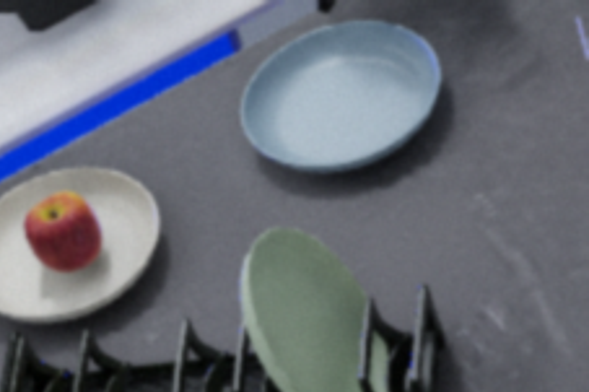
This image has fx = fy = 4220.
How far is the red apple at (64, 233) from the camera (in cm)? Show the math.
Physical span ≈ 7.7 cm
Edges: (46, 197), (82, 269)
Span in pixels = √((82 - 46)² + (269 - 197)²) = 80 px
Depth = focal length · physical span / span in pixels = 4220 · 7.7 / 80 = 406.2 cm
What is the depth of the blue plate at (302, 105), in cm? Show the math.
Physical span ≈ 19.1 cm
Edges: (244, 96), (437, 96)
Span in pixels = 437 - 244 = 193 px
Depth = focal length · physical span / span in pixels = 4220 · 19.1 / 193 = 417.6 cm
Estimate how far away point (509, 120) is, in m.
3.994
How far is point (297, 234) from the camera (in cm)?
379.1
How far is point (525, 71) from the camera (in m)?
4.033
